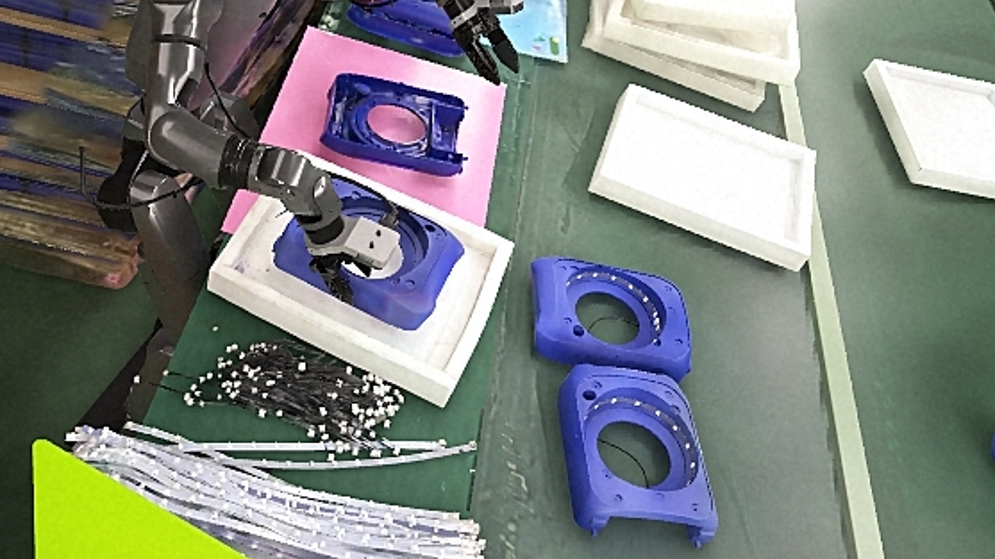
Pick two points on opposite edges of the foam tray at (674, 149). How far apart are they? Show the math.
Real size ≈ 35.0 cm
Opposite edges: (605, 137), (810, 213)
Apparent size = sqrt((810 - 605)^2 + (213 - 137)^2) = 219 px
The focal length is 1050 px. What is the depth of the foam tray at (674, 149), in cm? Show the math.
Distance = focal length * real size / apparent size = 1050 * 35.0 / 219 = 167.8 cm
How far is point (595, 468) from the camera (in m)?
1.27
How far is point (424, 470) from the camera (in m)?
1.26
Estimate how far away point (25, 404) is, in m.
2.02
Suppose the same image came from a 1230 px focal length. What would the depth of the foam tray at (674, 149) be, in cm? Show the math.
Distance = focal length * real size / apparent size = 1230 * 35.0 / 219 = 196.6 cm
